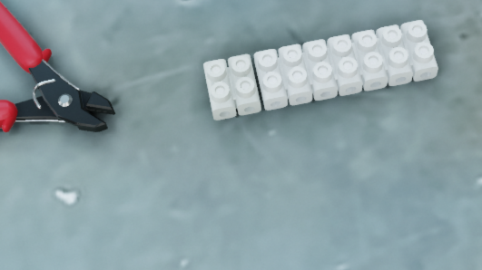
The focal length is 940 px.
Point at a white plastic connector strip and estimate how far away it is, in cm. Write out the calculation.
Location: (335, 74)
Endpoints: (258, 81), (432, 47)
Span in pixels = sqrt((432 - 258)**2 + (81 - 47)**2) = 177 px
True span ~ 7.5 cm
Distance from the camera = focal length * true span / span in pixels = 940 * 7.5 / 177 = 39.8 cm
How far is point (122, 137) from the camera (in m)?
0.409
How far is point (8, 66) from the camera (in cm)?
43.0
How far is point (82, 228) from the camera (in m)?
0.392
